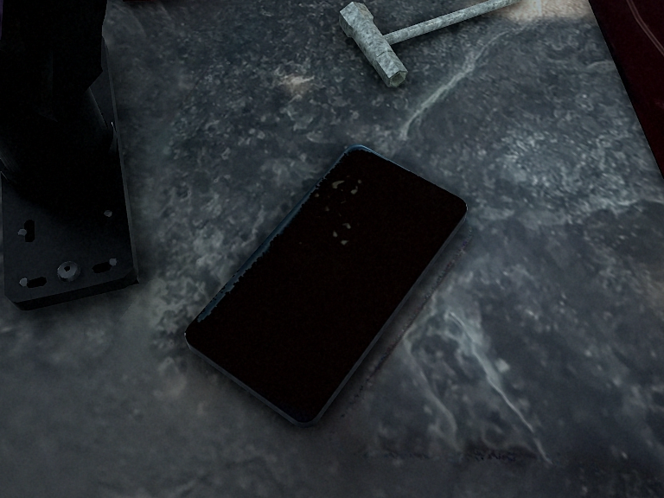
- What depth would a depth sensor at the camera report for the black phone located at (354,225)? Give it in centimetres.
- about 42.0 cm
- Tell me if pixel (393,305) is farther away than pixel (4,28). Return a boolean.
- true
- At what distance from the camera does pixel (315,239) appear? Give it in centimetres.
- about 41.5 cm
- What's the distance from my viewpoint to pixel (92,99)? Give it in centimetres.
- about 40.6 cm
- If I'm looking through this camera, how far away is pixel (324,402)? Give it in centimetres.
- about 36.5 cm
